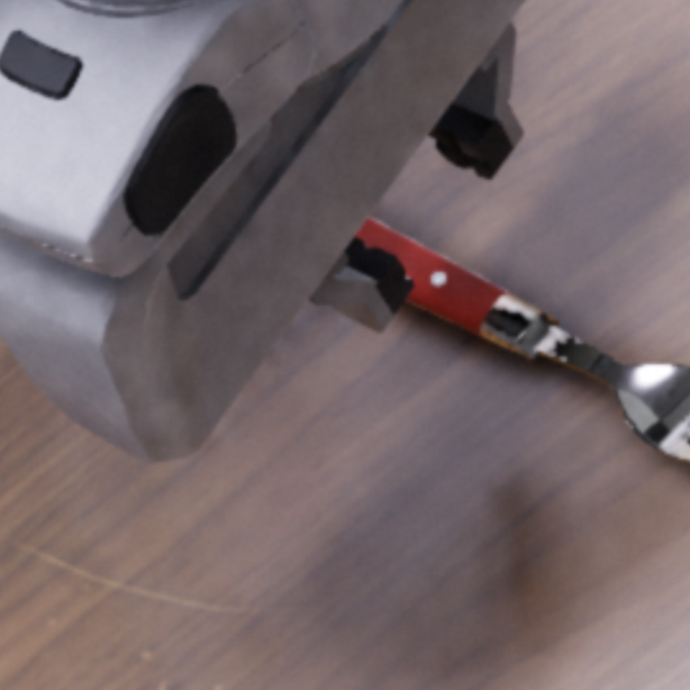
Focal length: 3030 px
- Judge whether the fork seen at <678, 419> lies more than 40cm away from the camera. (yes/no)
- yes
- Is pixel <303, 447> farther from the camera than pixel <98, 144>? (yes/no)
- yes
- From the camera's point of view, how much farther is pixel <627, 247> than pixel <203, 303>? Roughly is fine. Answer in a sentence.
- The camera's distance to pixel <627, 247> is greater than its distance to pixel <203, 303> by 12cm.
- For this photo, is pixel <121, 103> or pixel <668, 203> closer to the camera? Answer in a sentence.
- Looking at pixel <121, 103> and pixel <668, 203>, the camera sits closer to pixel <121, 103>.
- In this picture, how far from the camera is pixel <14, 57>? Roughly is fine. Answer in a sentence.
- The range from the camera to pixel <14, 57> is 63cm.
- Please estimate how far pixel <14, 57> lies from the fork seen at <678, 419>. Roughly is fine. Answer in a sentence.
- In the real scene, pixel <14, 57> and the fork seen at <678, 419> are separated by 21cm, point to point.
